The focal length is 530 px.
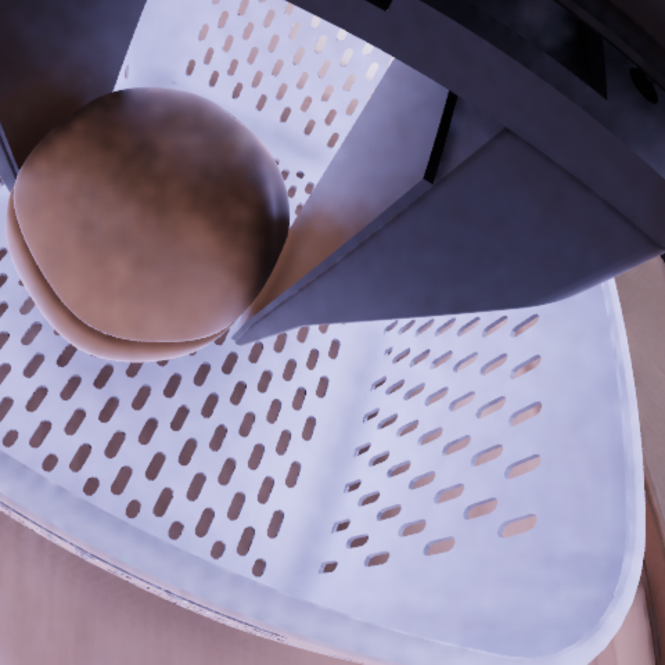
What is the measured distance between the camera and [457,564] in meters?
0.087

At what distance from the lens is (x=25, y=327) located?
4.71 inches

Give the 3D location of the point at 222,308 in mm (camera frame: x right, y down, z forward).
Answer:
(-16, -4, 78)

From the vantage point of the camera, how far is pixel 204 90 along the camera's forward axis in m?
0.198

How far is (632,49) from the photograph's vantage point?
1.19 inches

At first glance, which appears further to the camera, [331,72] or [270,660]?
[331,72]

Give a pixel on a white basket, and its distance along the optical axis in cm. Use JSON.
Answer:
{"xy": [435, 617], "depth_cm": 8.0}

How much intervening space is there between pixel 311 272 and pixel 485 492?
0.056 m

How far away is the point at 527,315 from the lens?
111 millimetres

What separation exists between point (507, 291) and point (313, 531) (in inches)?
3.86

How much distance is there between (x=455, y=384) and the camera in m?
0.121

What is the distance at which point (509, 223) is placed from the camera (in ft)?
0.139

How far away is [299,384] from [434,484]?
5.8cm

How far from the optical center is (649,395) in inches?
9.27

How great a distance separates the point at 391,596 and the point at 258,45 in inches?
7.36

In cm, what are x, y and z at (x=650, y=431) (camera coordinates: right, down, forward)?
(15.1, 5.0, 22.0)

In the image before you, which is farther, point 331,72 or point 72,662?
point 331,72

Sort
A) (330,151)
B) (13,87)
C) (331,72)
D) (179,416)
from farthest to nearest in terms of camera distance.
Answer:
(330,151)
(331,72)
(179,416)
(13,87)
